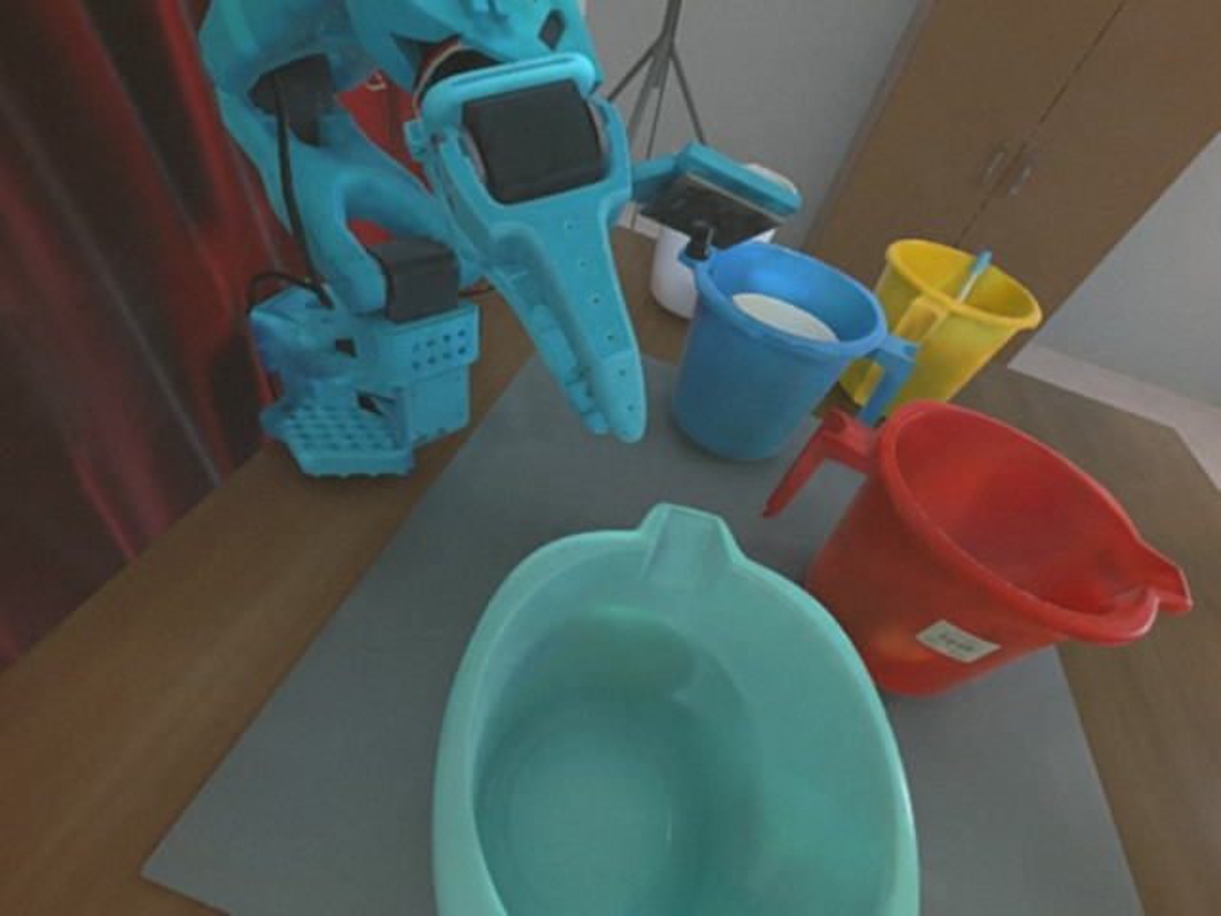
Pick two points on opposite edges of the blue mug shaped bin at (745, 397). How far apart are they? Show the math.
Actual size ≈ 14.0 cm
Edges: (683, 347), (911, 357)
Size in pixels = √((911 - 683)² + (357 - 347)²) = 228 px
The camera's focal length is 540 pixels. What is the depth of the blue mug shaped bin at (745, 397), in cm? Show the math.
Depth = focal length × actual size / size in pixels = 540 × 14.0 / 228 = 33.2 cm
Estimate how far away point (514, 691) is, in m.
0.200
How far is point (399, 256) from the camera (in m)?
0.229
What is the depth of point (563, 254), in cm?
13.8
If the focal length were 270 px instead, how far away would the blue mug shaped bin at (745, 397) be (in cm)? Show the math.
Depth = focal length × actual size / size in pixels = 270 × 14.0 / 228 = 16.6 cm
